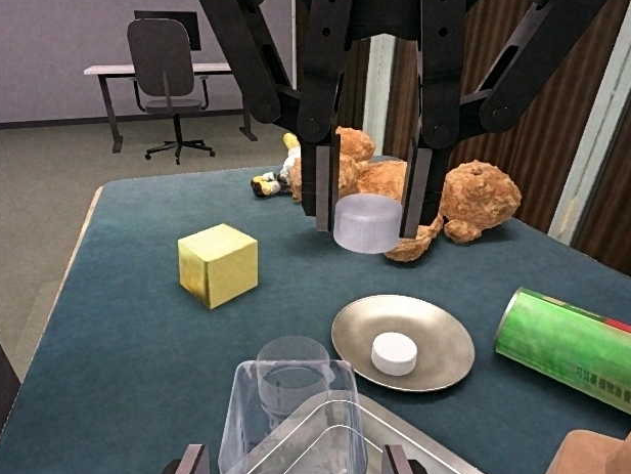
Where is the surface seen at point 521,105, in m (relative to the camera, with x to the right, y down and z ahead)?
(0.066, -0.042, 0.127)

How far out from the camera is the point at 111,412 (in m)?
0.295

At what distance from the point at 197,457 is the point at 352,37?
157mm

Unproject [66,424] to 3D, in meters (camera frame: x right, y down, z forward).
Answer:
(-0.194, 0.147, 0.284)

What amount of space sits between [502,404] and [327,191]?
267 mm

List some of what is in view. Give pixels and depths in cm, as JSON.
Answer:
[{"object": "yellow cube", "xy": [201, 258], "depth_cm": 39.6}, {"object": "clear water bottle", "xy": [299, 414], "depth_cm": 11.6}, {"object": "green chips can", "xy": [626, 368], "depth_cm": 28.2}, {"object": "round plate", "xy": [399, 314], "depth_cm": 40.8}]

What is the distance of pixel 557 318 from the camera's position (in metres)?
0.314

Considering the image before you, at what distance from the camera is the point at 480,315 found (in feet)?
1.359

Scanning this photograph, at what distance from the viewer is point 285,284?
0.462 metres

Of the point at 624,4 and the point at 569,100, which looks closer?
the point at 624,4

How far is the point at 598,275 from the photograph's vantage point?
49.1 centimetres

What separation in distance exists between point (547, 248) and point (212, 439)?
20.23 inches

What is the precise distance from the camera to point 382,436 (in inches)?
10.68

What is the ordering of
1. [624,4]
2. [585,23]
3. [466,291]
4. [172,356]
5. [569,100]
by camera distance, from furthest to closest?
[569,100] → [624,4] → [466,291] → [172,356] → [585,23]

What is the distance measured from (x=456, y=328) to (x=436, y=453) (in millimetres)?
150

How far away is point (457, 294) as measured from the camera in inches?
17.69

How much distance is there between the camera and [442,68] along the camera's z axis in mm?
122

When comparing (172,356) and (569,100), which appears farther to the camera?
(569,100)
